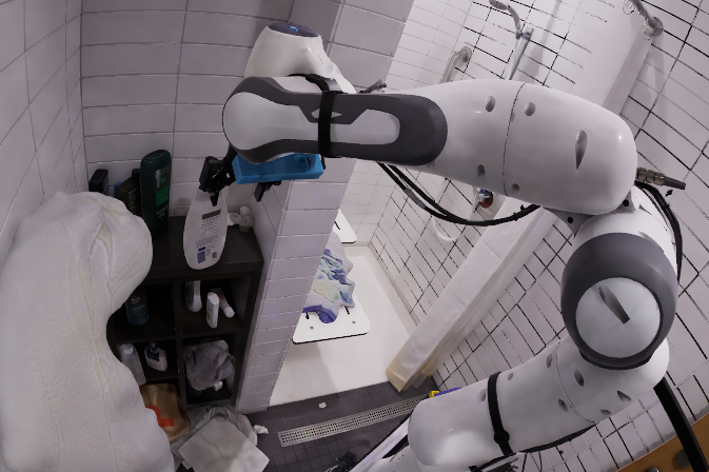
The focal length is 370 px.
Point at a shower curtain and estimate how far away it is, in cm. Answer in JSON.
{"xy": [483, 264], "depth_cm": 129.7}
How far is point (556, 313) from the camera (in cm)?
124.6
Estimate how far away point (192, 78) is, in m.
0.722
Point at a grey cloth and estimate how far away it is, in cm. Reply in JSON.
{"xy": [214, 360], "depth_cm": 124.8}
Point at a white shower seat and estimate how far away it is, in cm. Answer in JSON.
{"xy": [353, 327], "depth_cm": 146.0}
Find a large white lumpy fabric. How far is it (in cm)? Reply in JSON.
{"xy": [64, 431], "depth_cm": 28.0}
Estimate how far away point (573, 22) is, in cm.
92.0
